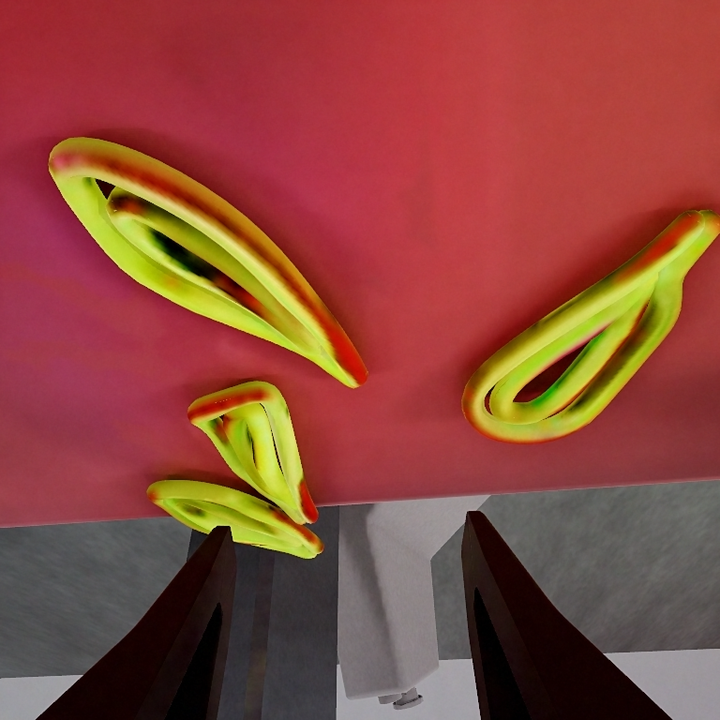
How far off is the yellow loop petal near (240, 457) from whoever took this picture (cm)? A rough figure will do. Digits only. Answer: 18
nearer the camera? the point at (262, 442) or the point at (200, 586) Answer: point at (200, 586)
Tell which is farther away: the point at (144, 708) or the point at (336, 616). Answer: point at (336, 616)
How far is the point at (564, 404) from where the picture was taken (cm)? A rough figure will do. Digits only. Answer: 16
how far away is the point at (381, 667) from the camera in this shot
[cm] A rough figure will do. Digits only. Answer: 72
From this vantage point, how far off is the point at (546, 696) (cm)? A rough figure will do. Digits only. Answer: 8
